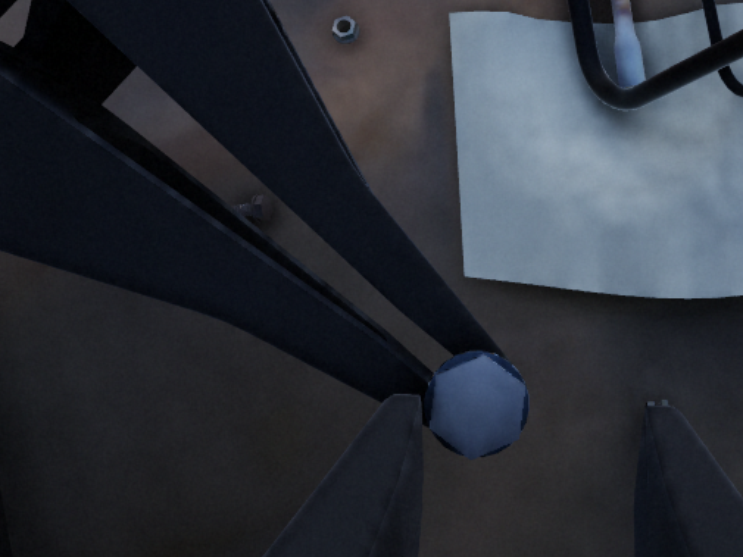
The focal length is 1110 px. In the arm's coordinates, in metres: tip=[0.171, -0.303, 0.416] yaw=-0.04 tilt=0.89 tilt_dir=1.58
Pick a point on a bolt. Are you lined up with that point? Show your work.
Bolt: at (496, 412)
Where the gripper would land if lowered vertically: (573, 527)
Gap right in the picture ≈ -0.005 m
Gap up in the picture ≈ 0.004 m
Picture right, in the arm's axes = (cos(yaw), sin(yaw)) = (cos(-0.04), sin(-0.04)) = (0.999, -0.040)
Picture up, in the arm's axes = (-sin(yaw), cos(yaw)) = (0.040, 0.999)
Move = gap right · picture right + gap up · picture up = -0.005 · (0.999, -0.040) + 0.004 · (0.040, 0.999) = (-0.005, 0.004) m
Target = tip + move = (0.171, -0.303) + (-0.005, 0.004) = (0.166, -0.299) m
Distance to move = √((-0.005)² + 0.004²) = 0.006 m
Lined up (within 0.02 m)? 0.006 < 0.02, so yes
